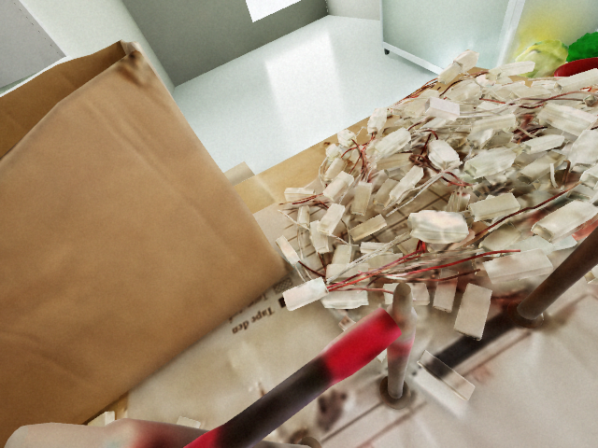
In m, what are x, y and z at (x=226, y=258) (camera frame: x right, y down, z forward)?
(-0.051, 0.024, 0.176)

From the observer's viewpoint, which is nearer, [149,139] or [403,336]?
[403,336]

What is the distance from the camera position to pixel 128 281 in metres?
0.159

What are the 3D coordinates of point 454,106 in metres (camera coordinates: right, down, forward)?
(0.115, -0.087, 0.185)

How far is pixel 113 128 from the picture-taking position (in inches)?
4.16

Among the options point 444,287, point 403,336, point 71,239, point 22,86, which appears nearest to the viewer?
point 403,336

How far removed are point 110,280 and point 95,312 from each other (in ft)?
0.101

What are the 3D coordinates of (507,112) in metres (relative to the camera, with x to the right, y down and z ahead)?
(0.159, -0.085, 0.190)

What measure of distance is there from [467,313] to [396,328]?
0.126m

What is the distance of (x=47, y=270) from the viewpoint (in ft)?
0.409

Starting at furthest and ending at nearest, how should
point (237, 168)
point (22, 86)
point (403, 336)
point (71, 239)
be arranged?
point (237, 168) > point (22, 86) > point (71, 239) > point (403, 336)

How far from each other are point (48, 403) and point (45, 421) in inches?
0.54

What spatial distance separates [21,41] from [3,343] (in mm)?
1703

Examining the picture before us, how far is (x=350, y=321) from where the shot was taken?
156 millimetres

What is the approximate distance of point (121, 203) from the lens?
0.411 ft

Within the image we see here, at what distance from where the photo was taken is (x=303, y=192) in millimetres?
256

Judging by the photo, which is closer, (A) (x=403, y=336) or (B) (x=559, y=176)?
(A) (x=403, y=336)

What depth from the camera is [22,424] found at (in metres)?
0.166

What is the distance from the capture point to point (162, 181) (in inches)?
5.06

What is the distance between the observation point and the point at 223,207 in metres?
0.155

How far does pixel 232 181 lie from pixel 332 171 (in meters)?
1.699

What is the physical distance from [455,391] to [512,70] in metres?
0.266
